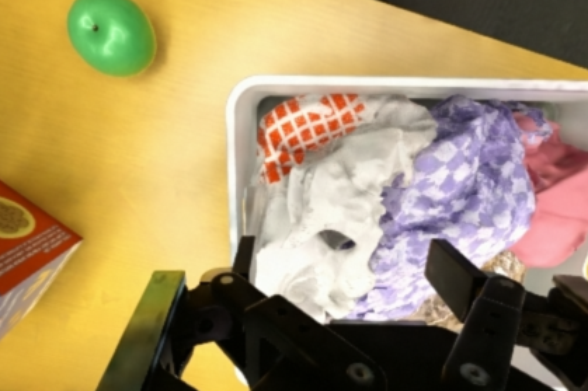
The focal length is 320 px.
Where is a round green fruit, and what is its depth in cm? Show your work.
Pixel: (105, 48)
Edges: (84, 60), (138, 6)
Span in pixels = √((138 − 84)² + (60 − 6)²) = 76 px
Actual span ≈ 7.5 cm
Distance = focal length × actual span ÷ span in pixels = 320 × 7.5 ÷ 76 = 31.6 cm
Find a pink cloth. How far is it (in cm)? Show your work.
Pixel: (560, 167)
Edges: (552, 266), (569, 144)
Span in pixels = √((569 − 552)² + (266 − 144)²) = 123 px
Actual span ≈ 13.6 cm
Distance = focal length × actual span ÷ span in pixels = 320 × 13.6 ÷ 123 = 35.4 cm
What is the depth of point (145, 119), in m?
0.389
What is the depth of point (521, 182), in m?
0.289
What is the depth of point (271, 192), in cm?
26.1
